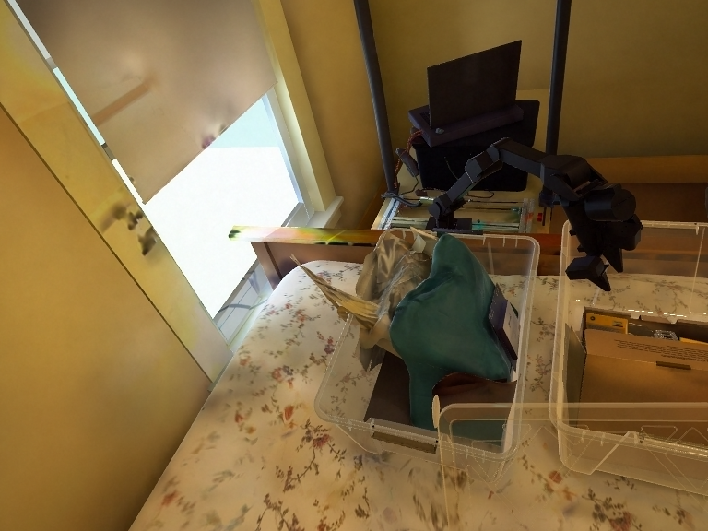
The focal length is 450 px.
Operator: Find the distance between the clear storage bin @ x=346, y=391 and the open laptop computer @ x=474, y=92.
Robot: Between the clear storage bin @ x=346, y=391 and the open laptop computer @ x=474, y=92, the distance is 1.14 metres.
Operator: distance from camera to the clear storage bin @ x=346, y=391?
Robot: The range from the camera to the clear storage bin @ x=346, y=391 is 1.02 metres.
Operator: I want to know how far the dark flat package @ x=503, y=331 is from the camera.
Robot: The dark flat package @ x=503, y=331 is at a depth of 0.98 metres.
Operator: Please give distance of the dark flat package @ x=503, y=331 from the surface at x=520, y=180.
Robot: In the real scene, the dark flat package @ x=503, y=331 and the surface at x=520, y=180 are separated by 0.83 metres, point to point.
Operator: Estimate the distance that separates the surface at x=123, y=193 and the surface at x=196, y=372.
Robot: A straight line from the surface at x=123, y=193 to the surface at x=196, y=372 would be 0.67 metres long.
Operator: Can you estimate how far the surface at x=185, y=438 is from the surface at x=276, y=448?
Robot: Going straight from the surface at x=276, y=448 to the surface at x=185, y=438 covers 0.26 metres.
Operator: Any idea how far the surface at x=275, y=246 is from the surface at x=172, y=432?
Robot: Measured in 3D, the distance from the surface at x=275, y=246 to the surface at x=172, y=432 is 0.72 metres.
